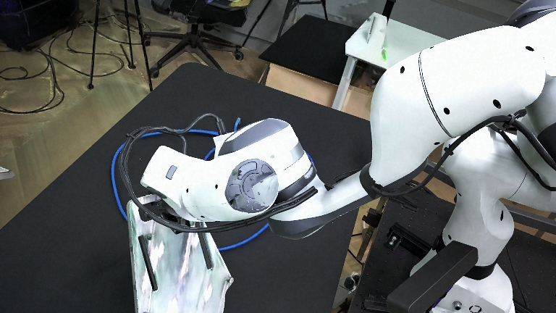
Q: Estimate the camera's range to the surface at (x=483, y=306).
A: about 1.010 m
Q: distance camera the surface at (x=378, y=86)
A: about 0.610 m
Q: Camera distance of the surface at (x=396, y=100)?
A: about 0.584 m
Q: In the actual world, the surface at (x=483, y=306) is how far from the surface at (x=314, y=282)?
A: about 0.342 m
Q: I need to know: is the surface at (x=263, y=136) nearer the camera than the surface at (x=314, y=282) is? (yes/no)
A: yes
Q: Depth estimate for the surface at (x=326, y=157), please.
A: about 1.475 m
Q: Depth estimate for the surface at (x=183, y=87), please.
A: about 1.617 m
